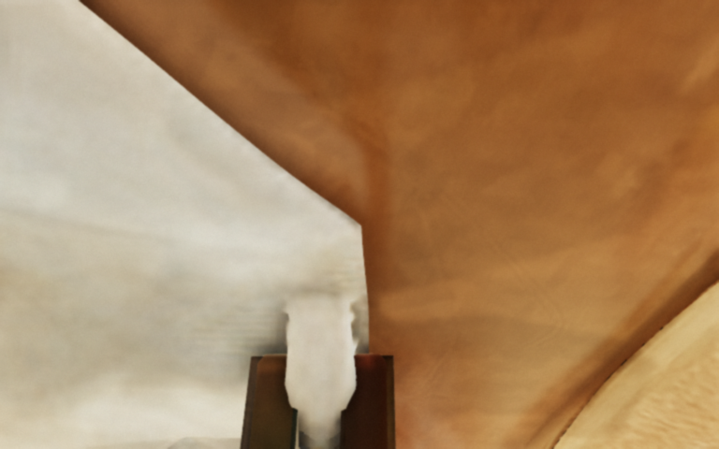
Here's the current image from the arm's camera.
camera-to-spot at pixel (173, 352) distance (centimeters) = 12.6
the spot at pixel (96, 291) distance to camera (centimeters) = 11.3
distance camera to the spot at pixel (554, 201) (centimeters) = 11.3
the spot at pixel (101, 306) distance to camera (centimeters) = 11.6
